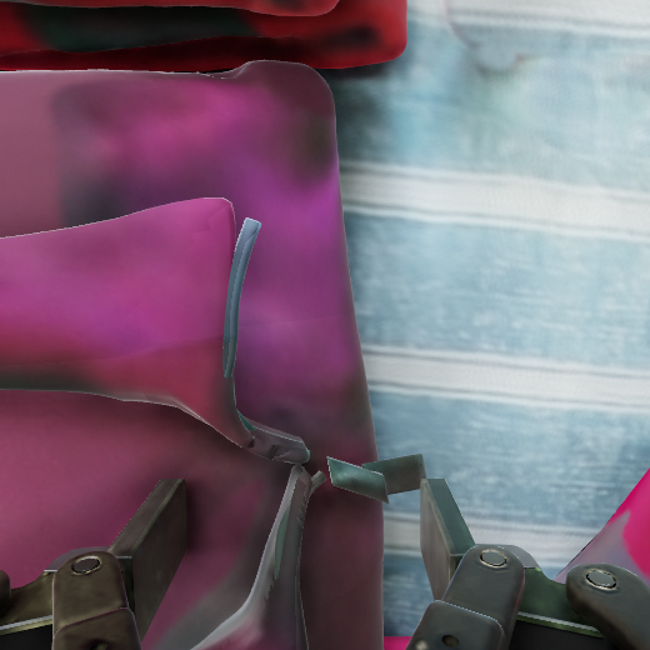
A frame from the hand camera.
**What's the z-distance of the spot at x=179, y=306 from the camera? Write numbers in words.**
twelve centimetres

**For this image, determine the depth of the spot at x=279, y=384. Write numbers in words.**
seventeen centimetres

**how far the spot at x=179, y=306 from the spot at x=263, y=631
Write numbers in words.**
nine centimetres

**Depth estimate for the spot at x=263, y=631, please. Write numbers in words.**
fourteen centimetres

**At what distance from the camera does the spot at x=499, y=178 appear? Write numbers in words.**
twenty-one centimetres

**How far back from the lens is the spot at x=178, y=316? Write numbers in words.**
twelve centimetres

